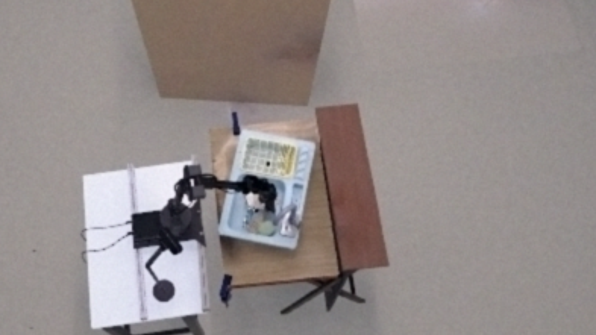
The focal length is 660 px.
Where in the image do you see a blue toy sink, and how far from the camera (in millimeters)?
(293, 196), 2299 millimeters

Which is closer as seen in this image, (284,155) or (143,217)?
(143,217)

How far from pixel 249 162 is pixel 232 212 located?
195mm

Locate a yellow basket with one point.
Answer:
(288, 164)

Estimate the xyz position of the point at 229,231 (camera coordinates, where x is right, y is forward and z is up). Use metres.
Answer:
(-0.227, 2.200, -0.213)

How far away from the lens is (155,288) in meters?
2.20

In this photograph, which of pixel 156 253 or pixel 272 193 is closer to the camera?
pixel 156 253

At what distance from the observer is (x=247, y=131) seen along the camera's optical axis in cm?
234.2

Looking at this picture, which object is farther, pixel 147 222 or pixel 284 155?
pixel 284 155

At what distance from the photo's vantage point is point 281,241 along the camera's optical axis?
2196 mm

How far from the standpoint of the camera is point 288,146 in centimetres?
233.5

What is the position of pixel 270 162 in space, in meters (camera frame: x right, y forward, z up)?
(-0.097, 2.350, 0.016)

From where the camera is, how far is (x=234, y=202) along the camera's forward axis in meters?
2.27

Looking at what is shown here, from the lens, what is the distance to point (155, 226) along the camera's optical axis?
2199mm

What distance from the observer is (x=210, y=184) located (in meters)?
1.95

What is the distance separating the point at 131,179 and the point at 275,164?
520 mm

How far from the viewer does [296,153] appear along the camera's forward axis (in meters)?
2.31

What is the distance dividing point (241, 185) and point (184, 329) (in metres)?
0.91

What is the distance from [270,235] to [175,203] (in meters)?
0.38
